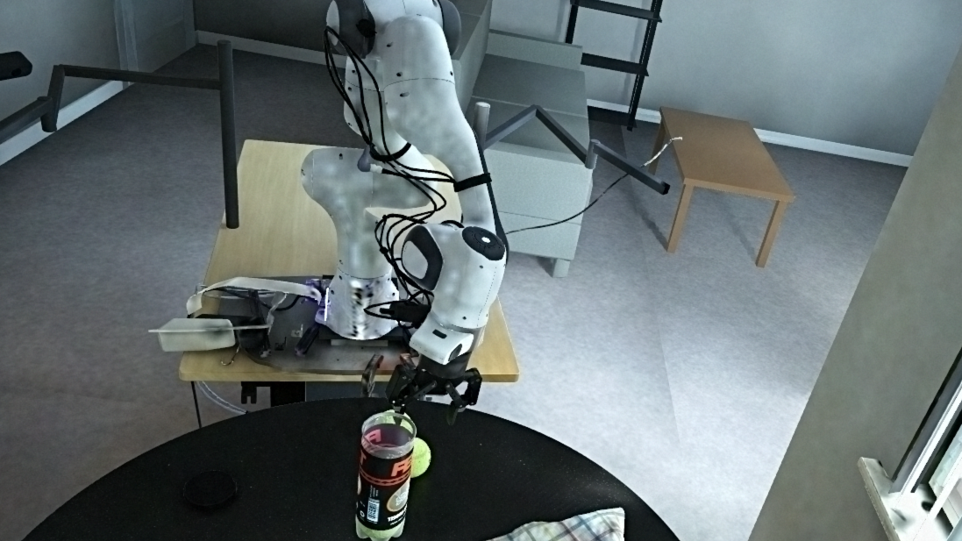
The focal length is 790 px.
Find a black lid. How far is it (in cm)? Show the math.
Pixel: (196, 493)
Opposite edges: (183, 490), (236, 490)
Size in the image = 236 - 183 = 53 px
True size ~ 7.9 cm
Distance from the camera = focal length * true size / size in the image = 790 * 7.9 / 53 = 117.8 cm
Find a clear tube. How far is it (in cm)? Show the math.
Pixel: (381, 516)
Opposite edges: (358, 476), (409, 482)
Size in the image = sqrt((409 - 358)**2 + (482 - 476)**2) = 51 px
True size ~ 7.4 cm
Distance from the camera = focal length * true size / size in the image = 790 * 7.4 / 51 = 114.6 cm
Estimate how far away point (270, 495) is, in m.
1.271
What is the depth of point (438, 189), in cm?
243.1
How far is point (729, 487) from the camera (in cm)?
260.5
